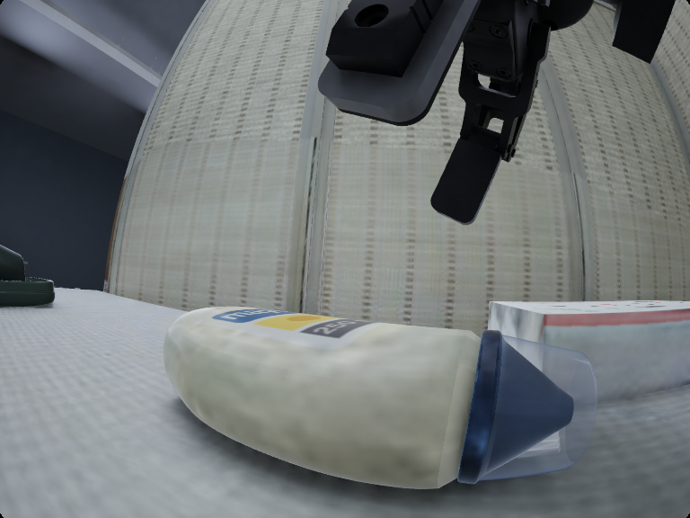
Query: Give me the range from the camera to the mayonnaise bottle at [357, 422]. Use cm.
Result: Roughly 6 centimeters.
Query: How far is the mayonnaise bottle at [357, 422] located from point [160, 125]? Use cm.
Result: Roughly 77 centimeters.
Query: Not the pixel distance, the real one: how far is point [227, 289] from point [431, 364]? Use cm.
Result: Roughly 48 centimeters.
